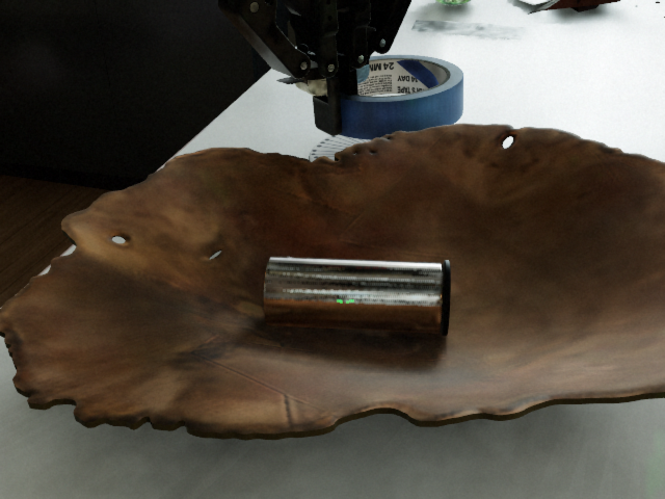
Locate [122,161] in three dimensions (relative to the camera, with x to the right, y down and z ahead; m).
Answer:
(-0.521, -0.217, 2.004)

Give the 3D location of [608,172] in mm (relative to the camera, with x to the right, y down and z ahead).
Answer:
(140, -39, 410)

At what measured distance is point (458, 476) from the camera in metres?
0.307

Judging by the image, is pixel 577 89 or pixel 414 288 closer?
pixel 414 288

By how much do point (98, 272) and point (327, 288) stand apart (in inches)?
4.06

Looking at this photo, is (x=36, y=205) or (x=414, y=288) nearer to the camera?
(x=414, y=288)

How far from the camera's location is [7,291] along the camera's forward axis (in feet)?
5.767

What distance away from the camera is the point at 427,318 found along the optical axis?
35.0 cm

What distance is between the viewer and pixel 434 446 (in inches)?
12.63

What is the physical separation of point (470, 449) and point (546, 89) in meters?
0.412

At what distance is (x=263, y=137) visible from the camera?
1.930 feet

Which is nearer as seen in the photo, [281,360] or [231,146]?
[281,360]

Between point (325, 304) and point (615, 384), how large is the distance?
124 millimetres

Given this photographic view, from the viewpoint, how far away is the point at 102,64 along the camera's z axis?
1.882 m

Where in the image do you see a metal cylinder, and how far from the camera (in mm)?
(333,298), 351 mm

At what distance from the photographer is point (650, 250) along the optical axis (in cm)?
36.4

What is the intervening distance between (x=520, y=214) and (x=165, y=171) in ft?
0.620

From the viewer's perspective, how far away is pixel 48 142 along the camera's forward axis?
2.053 metres
